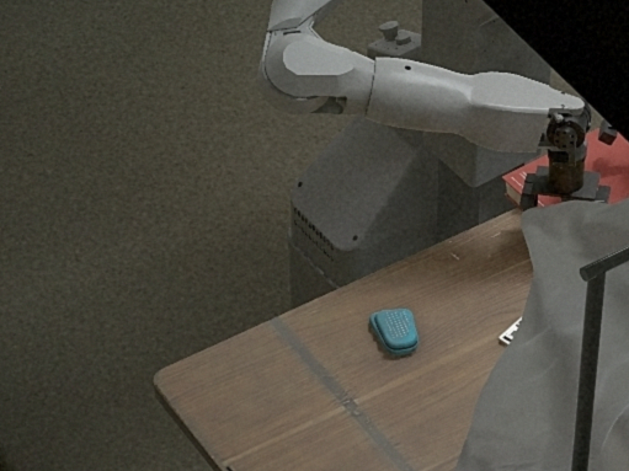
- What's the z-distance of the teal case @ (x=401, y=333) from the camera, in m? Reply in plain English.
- About 4.19m.
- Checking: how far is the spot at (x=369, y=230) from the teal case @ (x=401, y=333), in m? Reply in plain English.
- 0.91m or so.
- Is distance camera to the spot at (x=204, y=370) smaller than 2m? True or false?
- False
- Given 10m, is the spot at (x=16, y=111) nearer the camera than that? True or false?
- True
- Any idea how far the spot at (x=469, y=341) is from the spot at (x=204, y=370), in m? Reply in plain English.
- Looks like 0.41m.
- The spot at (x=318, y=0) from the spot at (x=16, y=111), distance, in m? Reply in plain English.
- About 1.84m.
